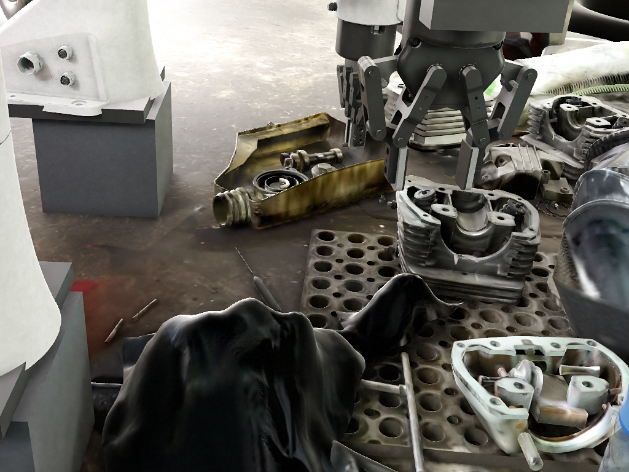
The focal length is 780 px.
range point <400, 234> to the black cloth at <166, 418>: 364 mm
estimated 3D distance, point <517, 426> to point <358, 424>: 130 mm
how much farther point <270, 133> is than point <517, 426>: 517 mm
greater camera distance (the black cloth at <166, 418>, point <400, 234>): Point <400, 234>
distant one of point <277, 301>, point <358, 424>: Point <277, 301>
